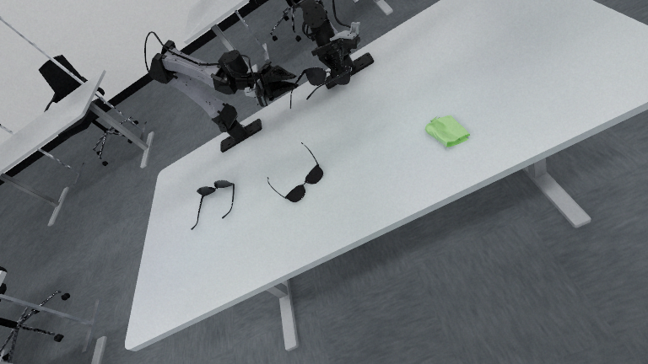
how far is it the black sunglasses at <218, 183> to the green cloth at <450, 132>
Answer in centimeters. No need to be exact. Return JSON. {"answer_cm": 80}
The green cloth width in centimeters? No need to be exact. Return JSON. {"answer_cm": 7}
Tell me which of the black sunglasses at <218, 183> and the green cloth is more distant from the lens. Return JSON. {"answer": "black sunglasses"}
